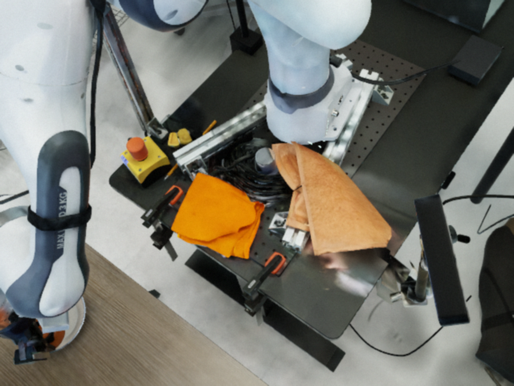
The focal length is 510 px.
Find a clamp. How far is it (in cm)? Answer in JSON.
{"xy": [149, 215], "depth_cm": 102.0}
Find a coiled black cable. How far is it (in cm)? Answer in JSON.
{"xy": [247, 168], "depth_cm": 102.9}
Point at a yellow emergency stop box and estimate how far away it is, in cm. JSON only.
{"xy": [142, 164], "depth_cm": 106.6}
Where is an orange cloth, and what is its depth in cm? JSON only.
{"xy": [219, 229], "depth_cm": 101.4}
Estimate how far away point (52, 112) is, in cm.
52.3
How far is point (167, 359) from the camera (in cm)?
93.1
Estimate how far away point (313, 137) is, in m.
1.03
